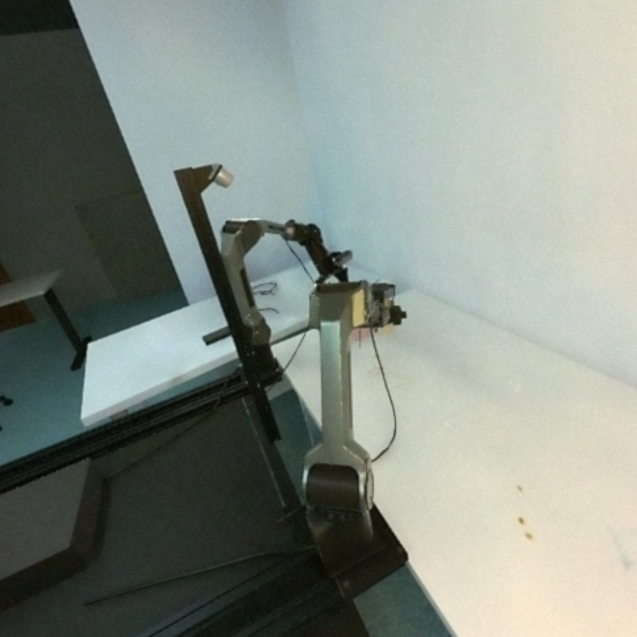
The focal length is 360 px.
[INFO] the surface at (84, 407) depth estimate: 44 inches.
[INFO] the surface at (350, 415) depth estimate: 21 inches.
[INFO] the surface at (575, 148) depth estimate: 27 inches.
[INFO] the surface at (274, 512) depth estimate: 27 inches.
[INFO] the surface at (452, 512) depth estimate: 24 inches.
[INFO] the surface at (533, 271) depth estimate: 34 inches.
